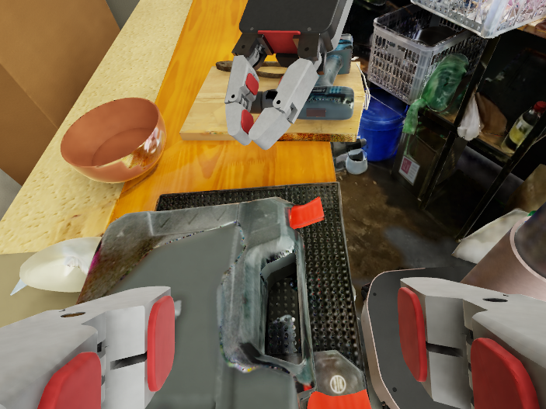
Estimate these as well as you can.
Which of the grey plastic crate near <455, 39> and the reddish-brown bowl near <133, 140> is the camera farther from?
Answer: The grey plastic crate
Ranking the green plastic bag near <434, 95> and point <497, 8> by distance from the camera, which comes out farther?
Answer: The green plastic bag near <434, 95>
Check: point <35, 85> nearer than 2 metres to camera? Answer yes or no.
Answer: Yes
Of point <58, 22> and point <342, 376>, is the latter farther from the camera? Answer yes or no.
Answer: No
Which lies at the greater depth: point <271, 372> or point <300, 284>?
Answer: Point <300, 284>
How far off is point <450, 60> from whoever took this picture?
Answer: Approx. 1.133 metres
